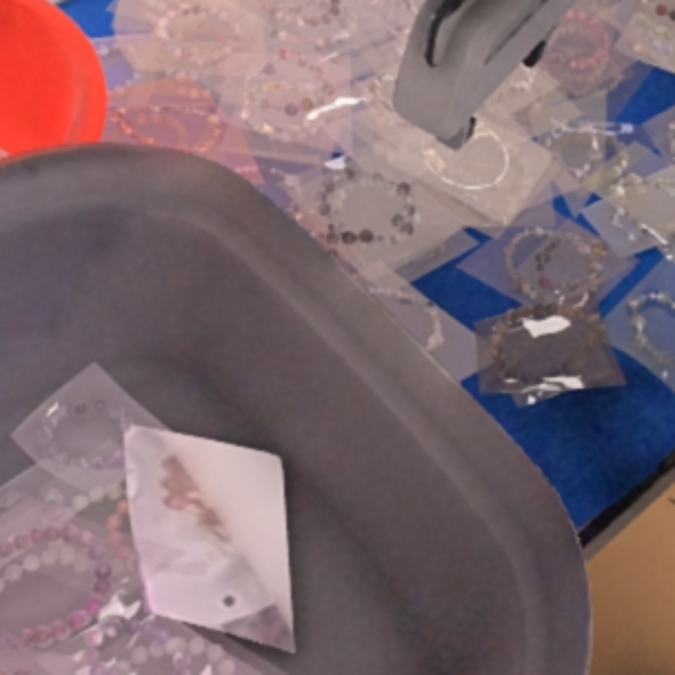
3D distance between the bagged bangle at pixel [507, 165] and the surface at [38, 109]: 12.6 in
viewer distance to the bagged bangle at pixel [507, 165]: 29.2 in
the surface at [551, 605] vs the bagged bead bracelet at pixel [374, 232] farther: The bagged bead bracelet at pixel [374, 232]
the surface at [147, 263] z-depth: 25.7 in
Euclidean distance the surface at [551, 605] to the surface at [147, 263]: 11.7 in
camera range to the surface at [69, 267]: 25.6 in
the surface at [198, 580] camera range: 23.7 in
